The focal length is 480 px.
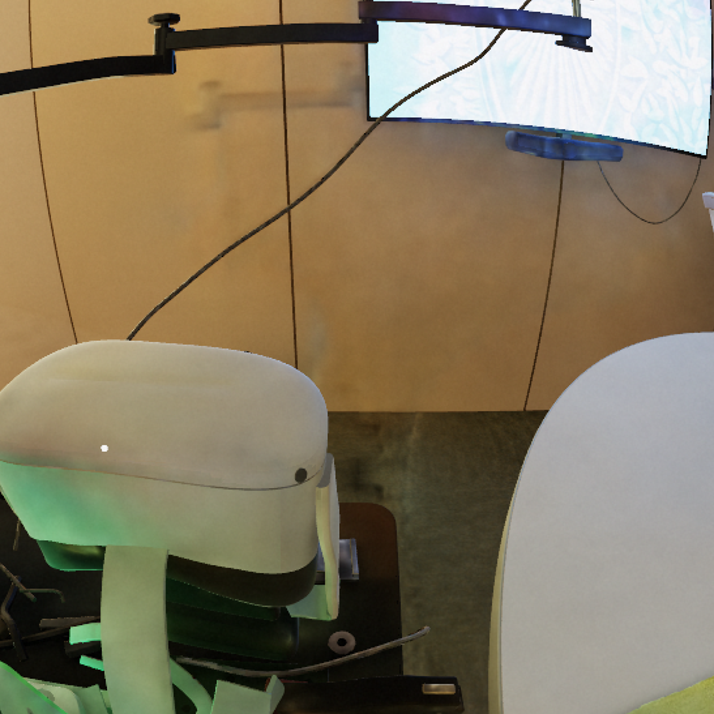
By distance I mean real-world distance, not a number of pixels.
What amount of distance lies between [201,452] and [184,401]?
1.02 inches

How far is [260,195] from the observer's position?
1445 millimetres

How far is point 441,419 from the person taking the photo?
1.807 m

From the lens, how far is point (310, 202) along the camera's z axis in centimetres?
146.2

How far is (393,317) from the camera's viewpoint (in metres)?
1.657

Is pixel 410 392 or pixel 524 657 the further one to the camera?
pixel 410 392

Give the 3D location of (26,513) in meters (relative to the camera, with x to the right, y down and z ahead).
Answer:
(-0.151, 0.074, 0.177)

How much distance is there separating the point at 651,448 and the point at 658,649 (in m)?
0.286

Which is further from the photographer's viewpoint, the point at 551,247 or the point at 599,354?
the point at 599,354

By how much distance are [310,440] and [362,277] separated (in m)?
1.435

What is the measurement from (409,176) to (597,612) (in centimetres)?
134.3

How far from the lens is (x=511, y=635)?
320 mm

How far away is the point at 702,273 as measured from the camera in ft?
5.165

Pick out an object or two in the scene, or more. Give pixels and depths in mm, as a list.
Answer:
- headset (127,436): 159 mm
- cord (239,671): 252 mm

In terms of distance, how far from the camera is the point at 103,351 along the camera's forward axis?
0.661 ft

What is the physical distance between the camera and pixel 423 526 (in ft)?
4.372

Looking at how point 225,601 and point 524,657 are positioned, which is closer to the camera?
point 225,601

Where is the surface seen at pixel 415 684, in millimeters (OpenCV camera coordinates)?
(38, 187, 231)
